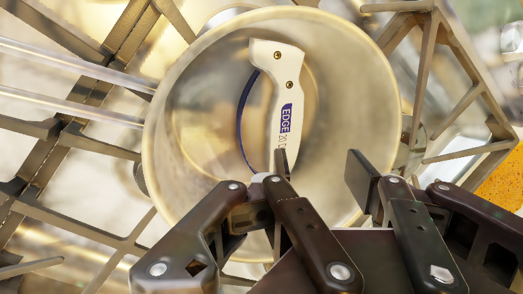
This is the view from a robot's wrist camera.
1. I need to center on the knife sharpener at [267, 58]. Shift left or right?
With respect to the fingers, the knife sharpener at [267, 58] is located on the left.
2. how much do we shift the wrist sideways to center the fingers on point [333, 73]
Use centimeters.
With respect to the gripper tips, the lateral displacement of point [333, 73] is 3.0 cm to the right.
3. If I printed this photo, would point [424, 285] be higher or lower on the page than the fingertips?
In the photo, point [424, 285] appears lower than the fingertips.
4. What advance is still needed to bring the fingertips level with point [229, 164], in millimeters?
The approach depth from the fingertips to point [229, 164] is about 95 mm.
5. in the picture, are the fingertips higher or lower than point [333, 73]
In the picture, the fingertips appear lower than point [333, 73].
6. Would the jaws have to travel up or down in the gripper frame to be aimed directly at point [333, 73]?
For pointing at point [333, 73], the required vertical shift in gripper coordinates is up.
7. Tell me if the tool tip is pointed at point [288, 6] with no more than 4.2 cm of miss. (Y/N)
N
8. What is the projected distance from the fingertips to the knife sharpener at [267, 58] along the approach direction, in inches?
Along the gripper's pointing direction, the knife sharpener at [267, 58] lies ahead of the fingertips by 3.5 in.
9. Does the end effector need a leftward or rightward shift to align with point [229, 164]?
To line up with point [229, 164], the gripper must shift left.
